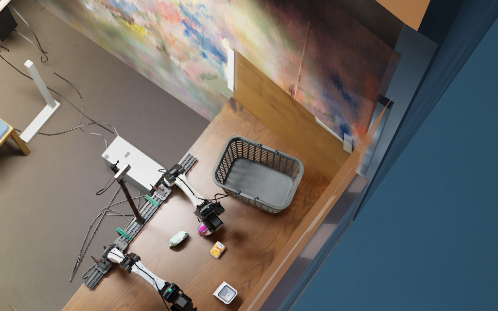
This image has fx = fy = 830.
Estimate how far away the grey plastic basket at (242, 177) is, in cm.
428.7
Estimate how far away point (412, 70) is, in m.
3.021
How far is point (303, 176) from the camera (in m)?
4.606
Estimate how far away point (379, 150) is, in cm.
384.2
